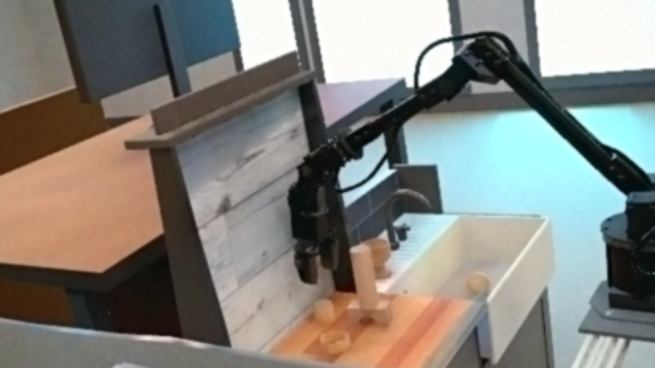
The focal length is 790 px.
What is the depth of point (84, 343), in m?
0.920
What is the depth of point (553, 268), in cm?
143.4
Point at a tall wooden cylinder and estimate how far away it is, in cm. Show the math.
Position in the image: (361, 257)
Endpoints: (359, 245), (369, 309)
Size in the image = √((369 − 359)² + (309 − 245)²) = 65 px
Physical size ≈ 9.6 cm
Distance = focal length × physical size ÷ size in the image = 790 × 9.6 ÷ 65 = 116.7 cm
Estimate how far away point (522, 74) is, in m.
0.916
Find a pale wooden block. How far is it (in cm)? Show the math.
Position in the image: (356, 318)
Endpoints: (348, 313), (393, 313)
Size in the image = 393 − 348 = 45 px
Physical size ≈ 6.5 cm
Distance = focal length × physical size ÷ size in the image = 790 × 6.5 ÷ 45 = 114.1 cm
